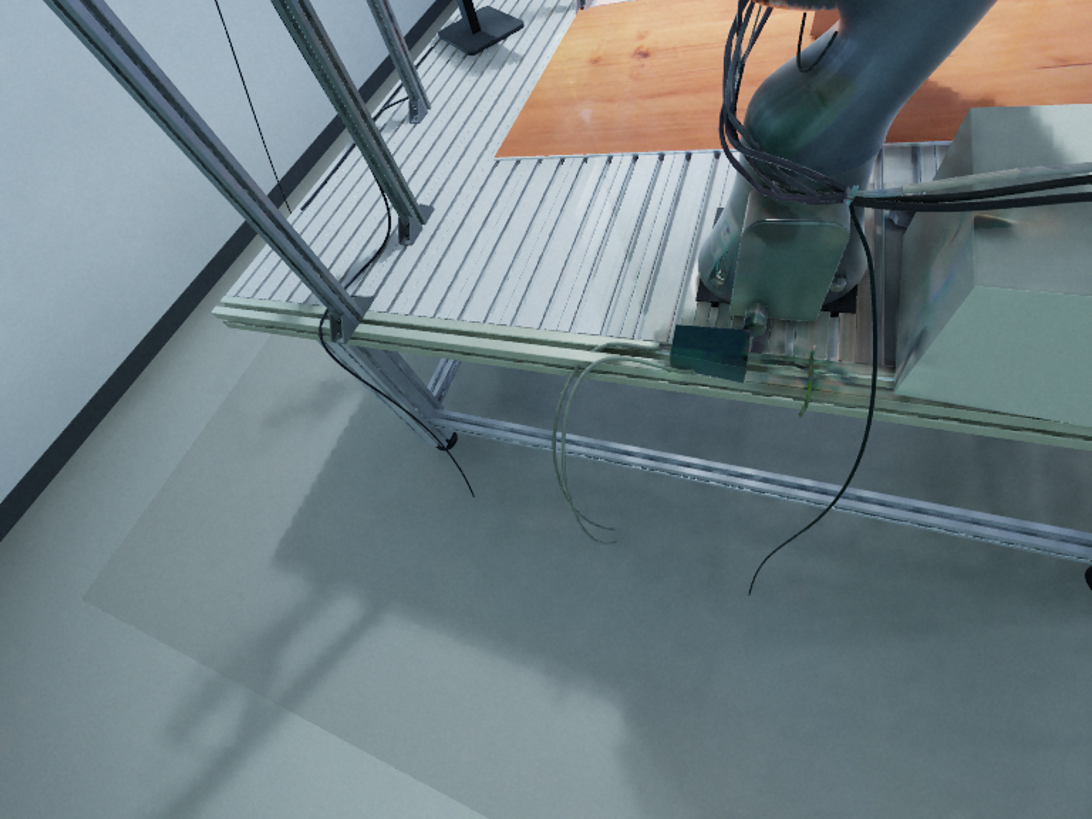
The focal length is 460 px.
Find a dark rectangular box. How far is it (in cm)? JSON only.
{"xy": [714, 354], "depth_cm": 52.4}
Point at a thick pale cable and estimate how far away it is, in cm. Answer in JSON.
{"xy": [1001, 177], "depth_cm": 35.3}
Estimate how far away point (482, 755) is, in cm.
104.2
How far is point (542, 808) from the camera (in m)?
0.970
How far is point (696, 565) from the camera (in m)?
1.138
